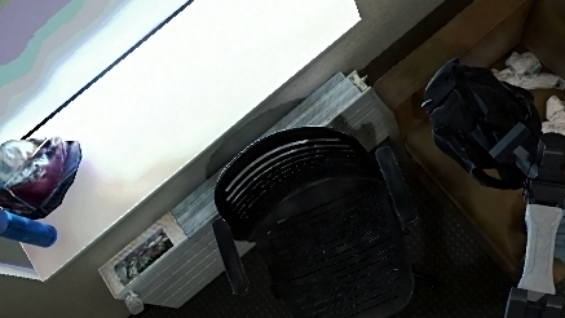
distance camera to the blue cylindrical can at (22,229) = 1.78 meters
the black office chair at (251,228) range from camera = 1.90 meters
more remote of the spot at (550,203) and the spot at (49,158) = The spot at (49,158)
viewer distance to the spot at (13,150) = 1.86 meters
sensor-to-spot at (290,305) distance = 1.94 meters
